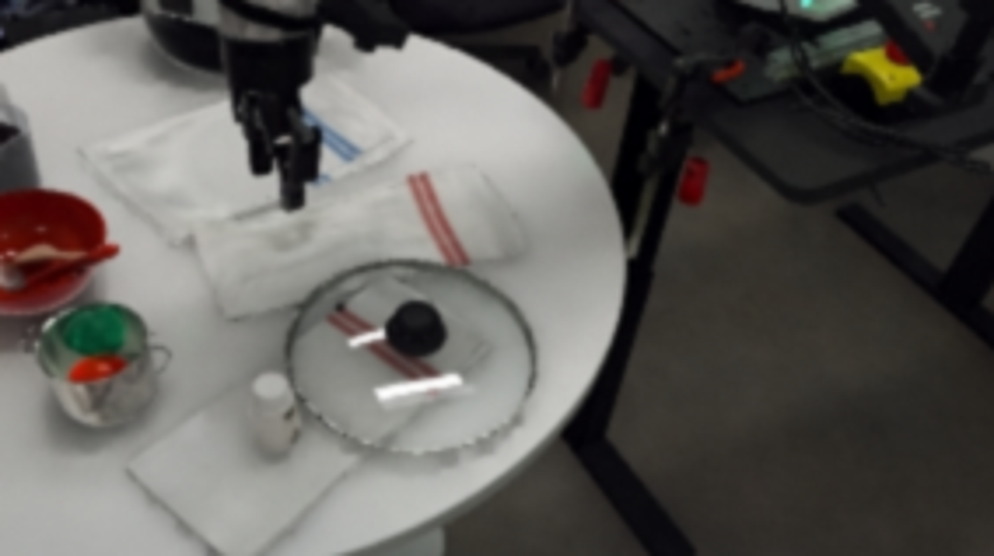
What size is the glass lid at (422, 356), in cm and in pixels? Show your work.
Actual span ≈ 24.4 cm
Opposite edges: (284, 356), (538, 356)
Span in the image = 538 - 284 = 254 px
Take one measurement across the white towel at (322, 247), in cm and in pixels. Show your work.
Actual span ≈ 35.0 cm
Opposite edges: (207, 275), (510, 203)
Span in the image = √((510 - 207)² + (275 - 203)²) = 311 px
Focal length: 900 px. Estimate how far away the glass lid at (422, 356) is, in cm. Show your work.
Distance = focal length × actual span / span in the image = 900 × 24.4 / 254 = 86.5 cm
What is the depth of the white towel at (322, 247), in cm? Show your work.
Distance = focal length × actual span / span in the image = 900 × 35.0 / 311 = 101.3 cm
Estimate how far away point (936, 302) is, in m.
2.016
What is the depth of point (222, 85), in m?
1.178
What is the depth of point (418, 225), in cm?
101.1
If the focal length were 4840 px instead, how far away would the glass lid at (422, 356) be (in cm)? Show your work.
Distance = focal length × actual span / span in the image = 4840 × 24.4 / 254 = 464.9 cm
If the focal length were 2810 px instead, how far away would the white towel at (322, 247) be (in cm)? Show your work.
Distance = focal length × actual span / span in the image = 2810 × 35.0 / 311 = 316.2 cm
